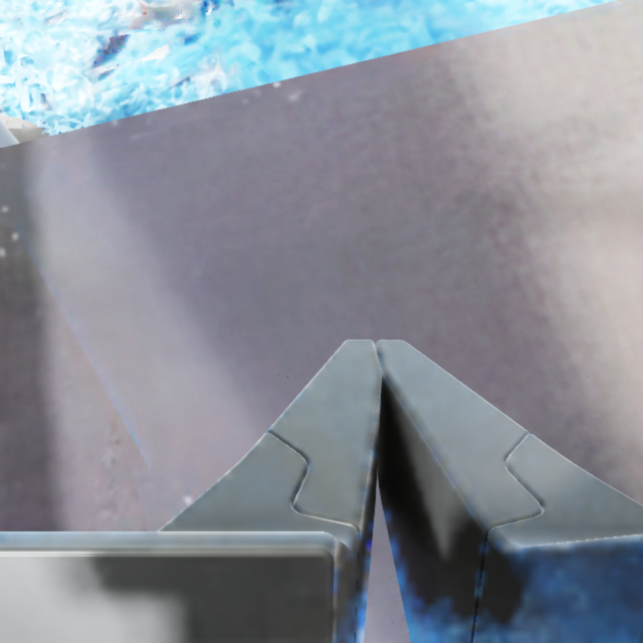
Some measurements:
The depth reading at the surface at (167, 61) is 853 mm.
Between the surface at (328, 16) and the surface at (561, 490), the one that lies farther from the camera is the surface at (328, 16).
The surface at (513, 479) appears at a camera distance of 65 mm.
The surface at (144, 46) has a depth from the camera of 864 mm.
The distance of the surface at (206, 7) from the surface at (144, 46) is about 88 mm.
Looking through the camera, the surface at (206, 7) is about 880 mm away.
